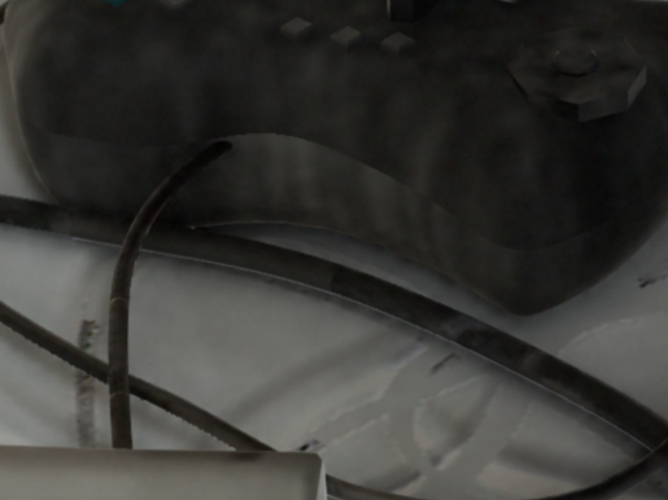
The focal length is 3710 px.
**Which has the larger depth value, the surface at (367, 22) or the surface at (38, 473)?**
the surface at (367, 22)

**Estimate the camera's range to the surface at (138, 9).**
roughly 763mm

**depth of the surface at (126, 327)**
roughly 717mm

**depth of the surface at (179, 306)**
roughly 764mm

